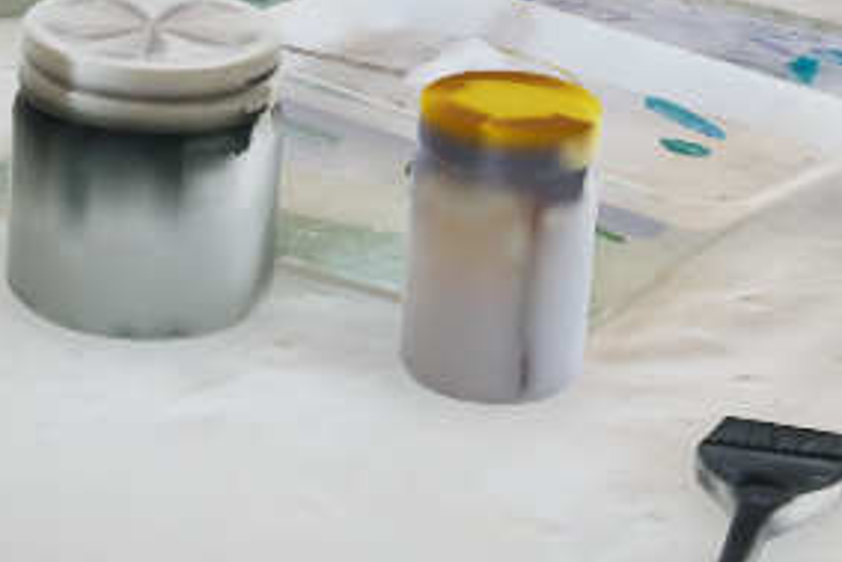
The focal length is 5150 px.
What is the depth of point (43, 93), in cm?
189.0
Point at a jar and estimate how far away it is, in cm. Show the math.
Location: (159, 185)
Opposite edges: (9, 193), (278, 209)
Span in pixels = sqrt((278 - 9)**2 + (209 - 193)**2) = 269 px
Actual span ~ 10.0 cm
Depth = focal length * actual span / span in pixels = 5150 * 10.0 / 269 = 191.4 cm
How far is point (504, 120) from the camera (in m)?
1.854
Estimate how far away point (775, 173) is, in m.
2.106
